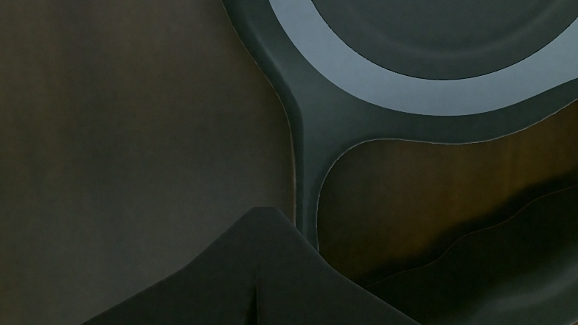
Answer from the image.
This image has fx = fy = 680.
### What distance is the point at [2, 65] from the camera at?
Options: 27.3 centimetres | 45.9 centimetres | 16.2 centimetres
16.2 centimetres

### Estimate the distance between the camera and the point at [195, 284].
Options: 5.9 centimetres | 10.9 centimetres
5.9 centimetres

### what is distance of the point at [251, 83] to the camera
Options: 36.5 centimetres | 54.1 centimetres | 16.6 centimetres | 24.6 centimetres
16.6 centimetres

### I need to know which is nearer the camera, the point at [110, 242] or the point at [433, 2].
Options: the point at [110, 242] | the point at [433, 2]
the point at [433, 2]

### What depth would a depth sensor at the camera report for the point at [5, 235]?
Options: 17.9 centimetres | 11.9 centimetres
17.9 centimetres

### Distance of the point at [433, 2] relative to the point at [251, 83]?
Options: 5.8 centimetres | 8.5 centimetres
5.8 centimetres

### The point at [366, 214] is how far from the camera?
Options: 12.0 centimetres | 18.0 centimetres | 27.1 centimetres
18.0 centimetres

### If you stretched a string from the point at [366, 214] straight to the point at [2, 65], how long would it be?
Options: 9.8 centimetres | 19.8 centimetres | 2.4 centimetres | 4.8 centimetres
9.8 centimetres

